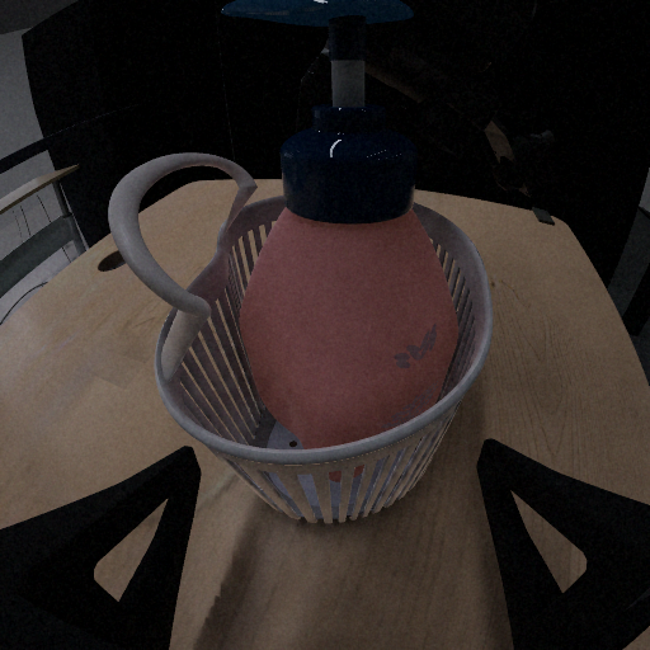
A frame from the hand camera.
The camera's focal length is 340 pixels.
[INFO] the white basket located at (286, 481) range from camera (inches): 2.9
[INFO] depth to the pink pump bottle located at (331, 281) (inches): 3.2
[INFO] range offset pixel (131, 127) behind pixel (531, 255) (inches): 37.8
